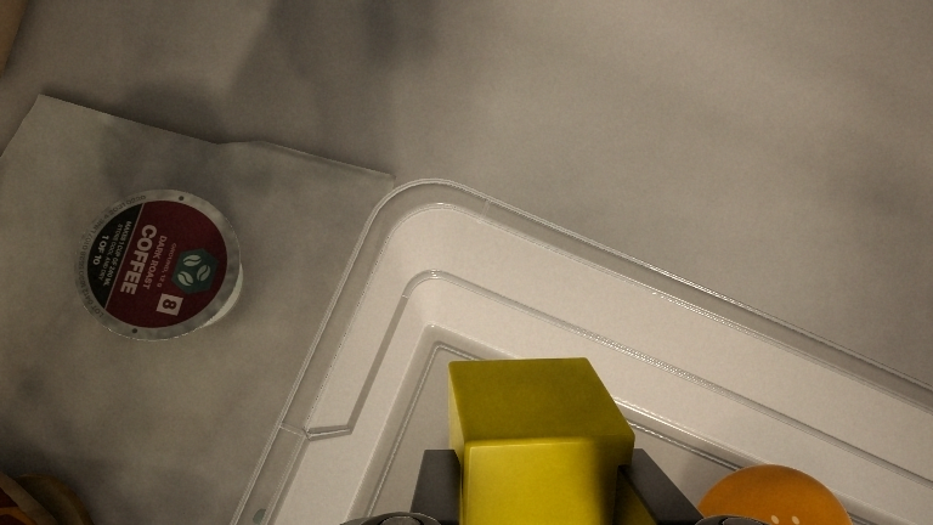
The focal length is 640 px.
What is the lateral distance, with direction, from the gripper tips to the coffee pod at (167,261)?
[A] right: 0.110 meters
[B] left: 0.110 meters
[B] left: 0.110 meters
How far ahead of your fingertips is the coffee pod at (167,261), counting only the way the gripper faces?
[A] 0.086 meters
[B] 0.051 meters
[A] 0.086 meters
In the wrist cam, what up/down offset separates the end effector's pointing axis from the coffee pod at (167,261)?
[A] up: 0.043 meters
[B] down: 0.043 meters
[A] up: 0.043 meters
